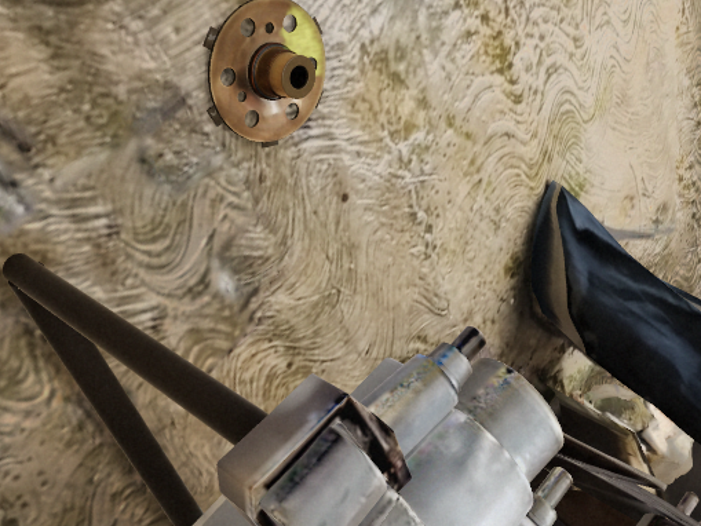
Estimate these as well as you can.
Operator: ok so the grey engine crankcase seen at <440, 426> and the point at <110, 391>, which one is further away from the camera in this shot
Robot: Measured from the camera, the farther of the grey engine crankcase seen at <440, 426> and the point at <110, 391> is the point at <110, 391>.
Operator: Compared with the point at <236, 114>, is the point at <667, 368> closer to the camera?
Robot: No.
Operator: Depth estimate for the brown metal gear disc seen at <287, 66>, please.
Robot: From where the picture was taken, the brown metal gear disc seen at <287, 66> is about 559 millimeters away.
Operator: How far is the point at <15, 293> from where the picture was taken?
Robot: The point at <15, 293> appears at a camera distance of 506 millimeters.
